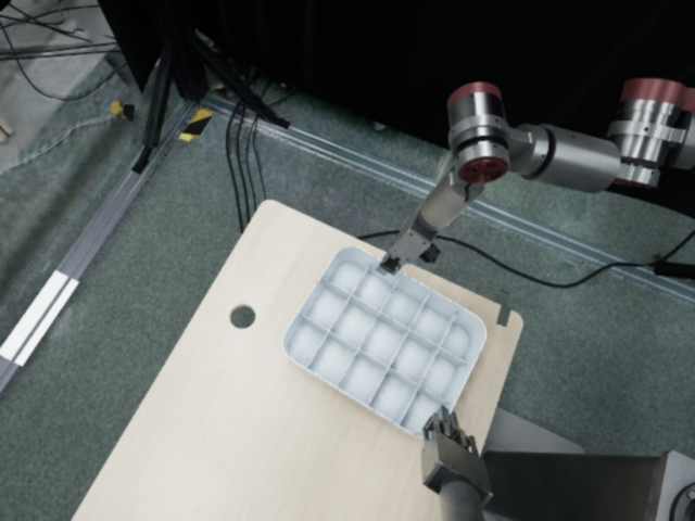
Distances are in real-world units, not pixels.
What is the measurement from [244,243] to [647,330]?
4.652ft

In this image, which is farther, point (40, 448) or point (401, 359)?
point (40, 448)

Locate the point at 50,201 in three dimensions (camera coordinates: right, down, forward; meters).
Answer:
(-0.979, -0.195, 1.632)

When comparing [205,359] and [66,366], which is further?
[66,366]

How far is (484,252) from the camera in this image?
1716 mm

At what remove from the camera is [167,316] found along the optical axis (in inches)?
60.56

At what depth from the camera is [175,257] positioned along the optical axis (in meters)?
1.605

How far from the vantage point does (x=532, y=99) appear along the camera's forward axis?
4.857 feet

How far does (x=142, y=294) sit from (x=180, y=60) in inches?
30.16

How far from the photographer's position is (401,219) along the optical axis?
1.729 metres

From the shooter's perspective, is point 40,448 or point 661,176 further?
point 661,176

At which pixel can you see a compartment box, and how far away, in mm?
[401,339], 933 mm

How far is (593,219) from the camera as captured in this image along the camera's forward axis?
5.912 ft

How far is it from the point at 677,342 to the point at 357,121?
4.427 feet

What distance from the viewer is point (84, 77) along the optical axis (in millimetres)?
1810

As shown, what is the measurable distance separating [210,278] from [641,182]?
1.261 m

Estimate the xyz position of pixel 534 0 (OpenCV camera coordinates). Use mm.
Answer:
(446, -619, 1179)

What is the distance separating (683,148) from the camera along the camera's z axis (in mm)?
638
